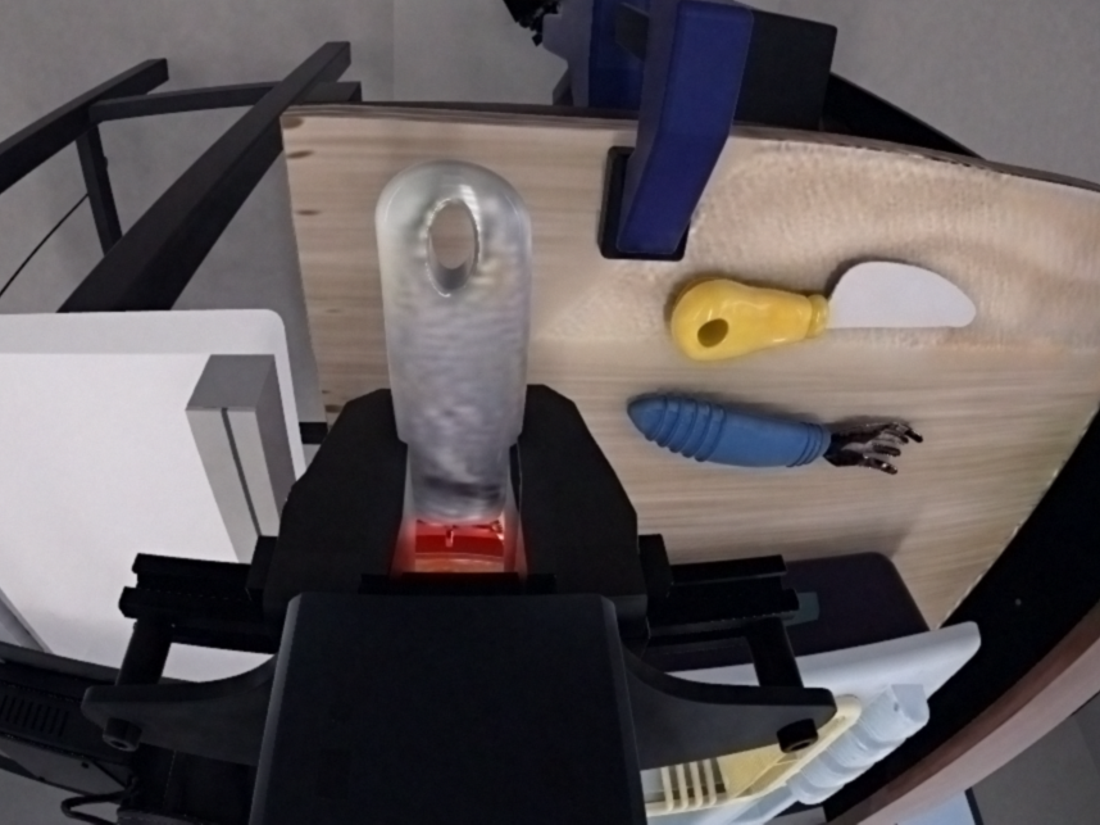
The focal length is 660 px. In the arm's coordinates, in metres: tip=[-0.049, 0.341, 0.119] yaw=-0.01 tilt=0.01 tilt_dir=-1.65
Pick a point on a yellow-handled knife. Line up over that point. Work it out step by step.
Yellow-handled knife: pixel (890, 294)
Where the gripper would land: (461, 231)
Gap right in the picture: about 0.150 m
Gap up in the picture: about -0.016 m
Picture right, in the arm's axes = (cos(yaw), sin(yaw)) = (cos(-0.01), sin(-0.01)) = (1.000, -0.010)
Picture up, in the arm's axes = (-sin(yaw), cos(yaw)) = (0.010, 1.000)
Move = gap right * picture right + gap up * picture up = 0.150 * (1.000, -0.010) + (-0.016) * (0.010, 1.000) = (0.150, -0.018) m
Target = tip + move = (-0.049, 0.341) + (0.150, -0.018) = (0.101, 0.323) m
Length of the move = sqrt(0.150^2 + (-0.018)^2) = 0.151 m
Lined up before moving (within 0.02 m)? 0.151 >= 0.02, so no
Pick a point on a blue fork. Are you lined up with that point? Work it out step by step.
Blue fork: pixel (760, 448)
Where the gripper would land: (461, 231)
Gap right in the picture: about 0.108 m
Gap up in the picture: about -0.074 m
Picture right, in the arm's axes = (cos(yaw), sin(yaw)) = (cos(-0.01), sin(-0.01)) = (1.000, -0.010)
Picture up, in the arm's axes = (-sin(yaw), cos(yaw)) = (0.010, 1.000)
Move = gap right * picture right + gap up * picture up = 0.108 * (1.000, -0.010) + (-0.074) * (0.010, 1.000) = (0.107, -0.075) m
Target = tip + move = (-0.049, 0.341) + (0.107, -0.075) = (0.058, 0.266) m
Length of the move = sqrt(0.107^2 + (-0.075)^2) = 0.131 m
Lined up (within 0.02 m)? 0.131 >= 0.02, so no
